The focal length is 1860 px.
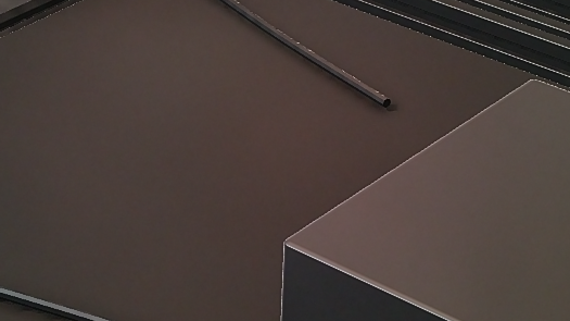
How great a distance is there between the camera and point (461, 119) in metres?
1.159

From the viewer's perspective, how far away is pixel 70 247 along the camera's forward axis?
3.342 ft

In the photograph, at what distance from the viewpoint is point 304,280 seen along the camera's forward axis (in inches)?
35.56

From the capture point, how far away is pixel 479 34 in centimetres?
124.3

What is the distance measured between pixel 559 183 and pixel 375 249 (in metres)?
0.119

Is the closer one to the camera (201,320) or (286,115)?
(201,320)

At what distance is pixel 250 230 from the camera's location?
3.413 ft

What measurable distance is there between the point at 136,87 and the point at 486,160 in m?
0.288

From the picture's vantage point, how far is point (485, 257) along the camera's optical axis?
89.8 centimetres

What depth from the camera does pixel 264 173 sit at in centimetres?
109.4

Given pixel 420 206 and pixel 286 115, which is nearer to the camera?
pixel 420 206

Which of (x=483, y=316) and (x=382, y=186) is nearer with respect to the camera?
(x=483, y=316)

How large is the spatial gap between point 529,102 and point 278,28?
0.271 meters

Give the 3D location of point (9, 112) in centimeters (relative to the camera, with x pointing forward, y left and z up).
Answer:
(114.6, 17.0, 2.9)

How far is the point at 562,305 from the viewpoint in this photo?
0.865 meters

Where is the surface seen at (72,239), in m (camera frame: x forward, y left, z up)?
(1.025, 0.117, -0.044)

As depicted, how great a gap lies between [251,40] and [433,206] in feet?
1.105

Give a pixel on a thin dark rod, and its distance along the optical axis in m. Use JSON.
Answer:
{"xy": [372, 96], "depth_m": 1.168}
